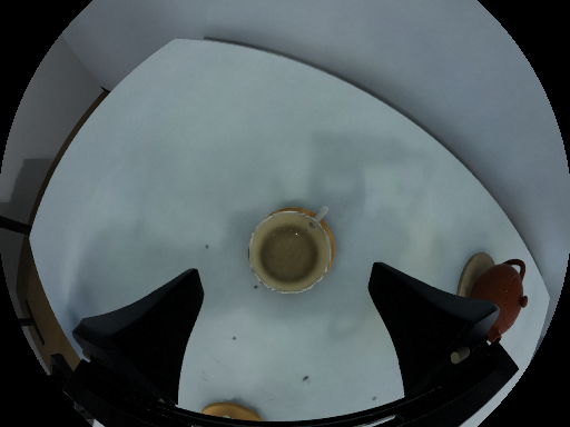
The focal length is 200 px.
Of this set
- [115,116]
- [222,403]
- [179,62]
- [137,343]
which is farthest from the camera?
[179,62]

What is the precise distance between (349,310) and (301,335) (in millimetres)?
49

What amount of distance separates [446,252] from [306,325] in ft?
0.584

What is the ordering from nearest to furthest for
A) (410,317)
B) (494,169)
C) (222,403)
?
(410,317), (222,403), (494,169)

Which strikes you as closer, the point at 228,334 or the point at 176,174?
the point at 228,334

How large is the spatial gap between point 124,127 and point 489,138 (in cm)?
51.9

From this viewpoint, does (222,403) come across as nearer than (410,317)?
No

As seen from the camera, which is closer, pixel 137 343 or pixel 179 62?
pixel 137 343

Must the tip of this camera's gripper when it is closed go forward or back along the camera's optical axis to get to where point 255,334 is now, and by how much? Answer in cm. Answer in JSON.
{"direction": "forward", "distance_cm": 5.1}

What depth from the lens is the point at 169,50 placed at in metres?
0.268

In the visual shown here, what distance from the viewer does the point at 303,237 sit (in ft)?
0.540

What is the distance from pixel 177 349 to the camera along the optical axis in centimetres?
6.7

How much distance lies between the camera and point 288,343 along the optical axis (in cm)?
15.4

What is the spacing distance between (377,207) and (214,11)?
0.407 meters

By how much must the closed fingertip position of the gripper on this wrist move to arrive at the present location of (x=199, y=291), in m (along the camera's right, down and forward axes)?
(-0.050, 0.007, -0.003)

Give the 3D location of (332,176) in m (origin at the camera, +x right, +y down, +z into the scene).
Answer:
(0.048, -0.037, 0.193)

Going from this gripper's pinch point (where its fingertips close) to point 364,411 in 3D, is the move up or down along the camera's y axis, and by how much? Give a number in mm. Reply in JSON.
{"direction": "down", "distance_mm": 20}

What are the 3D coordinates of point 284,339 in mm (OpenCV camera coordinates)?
(-1, 115, 154)

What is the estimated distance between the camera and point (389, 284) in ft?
0.279

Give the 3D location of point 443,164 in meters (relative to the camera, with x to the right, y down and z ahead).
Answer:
(0.214, -0.067, 0.201)

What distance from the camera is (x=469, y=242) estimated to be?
6.90 inches

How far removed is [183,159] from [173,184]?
0.030 meters

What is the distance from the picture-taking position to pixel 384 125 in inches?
8.35

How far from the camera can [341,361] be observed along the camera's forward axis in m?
0.148

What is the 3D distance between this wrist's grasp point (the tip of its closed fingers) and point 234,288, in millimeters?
83

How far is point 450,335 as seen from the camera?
39 mm

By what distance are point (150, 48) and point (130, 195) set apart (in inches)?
22.40
